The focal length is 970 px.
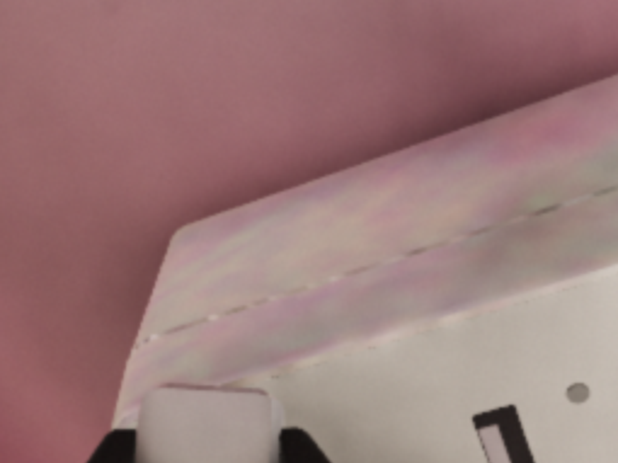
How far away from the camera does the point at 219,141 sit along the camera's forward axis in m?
0.20

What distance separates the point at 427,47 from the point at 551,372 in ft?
0.25

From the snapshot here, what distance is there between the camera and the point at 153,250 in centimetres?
21.0

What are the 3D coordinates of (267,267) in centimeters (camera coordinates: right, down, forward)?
(-0.7, 0.6, 17.0)

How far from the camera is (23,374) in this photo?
22.4cm

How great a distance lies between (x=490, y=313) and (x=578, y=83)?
76mm

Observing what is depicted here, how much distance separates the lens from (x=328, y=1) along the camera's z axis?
0.613 feet

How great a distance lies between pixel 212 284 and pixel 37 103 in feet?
0.19

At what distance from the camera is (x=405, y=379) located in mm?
141

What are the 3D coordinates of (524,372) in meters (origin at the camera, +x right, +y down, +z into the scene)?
(0.030, 0.020, 0.141)

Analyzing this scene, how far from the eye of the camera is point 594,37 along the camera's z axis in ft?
0.63

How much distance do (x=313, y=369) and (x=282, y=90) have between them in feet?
0.24

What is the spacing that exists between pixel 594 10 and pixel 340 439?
0.10 meters

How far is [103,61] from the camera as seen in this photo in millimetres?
191

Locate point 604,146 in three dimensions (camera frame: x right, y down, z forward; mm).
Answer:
(48, -14, 165)

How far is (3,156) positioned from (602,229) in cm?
12.2

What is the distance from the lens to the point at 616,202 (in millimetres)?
147

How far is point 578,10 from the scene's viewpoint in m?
0.19
